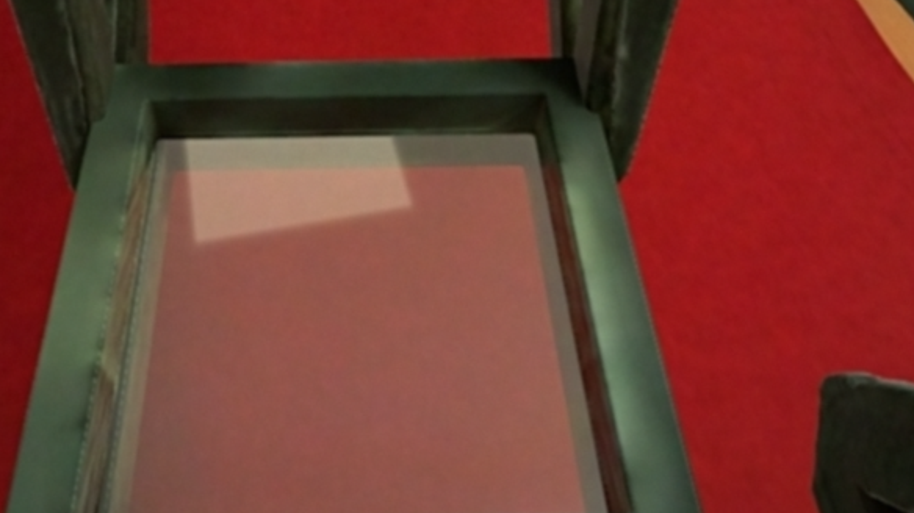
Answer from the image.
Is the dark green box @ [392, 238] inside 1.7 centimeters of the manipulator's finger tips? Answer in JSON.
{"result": false}

